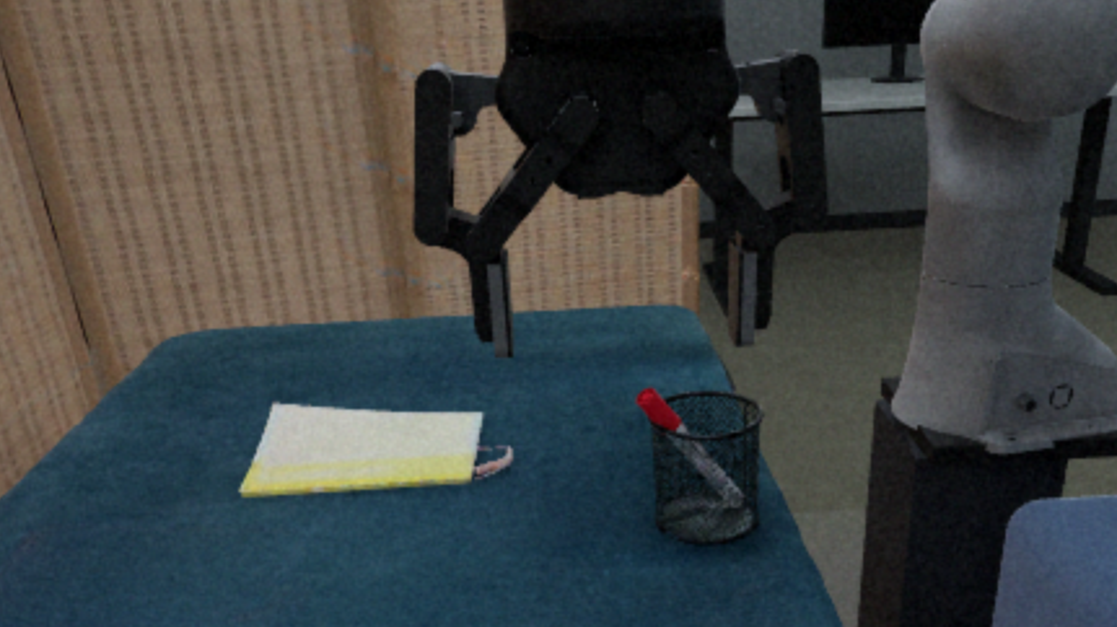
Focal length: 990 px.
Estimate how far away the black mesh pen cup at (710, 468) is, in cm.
77.5
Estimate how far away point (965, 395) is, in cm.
88.6
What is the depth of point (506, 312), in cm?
36.7
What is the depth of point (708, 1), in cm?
31.2
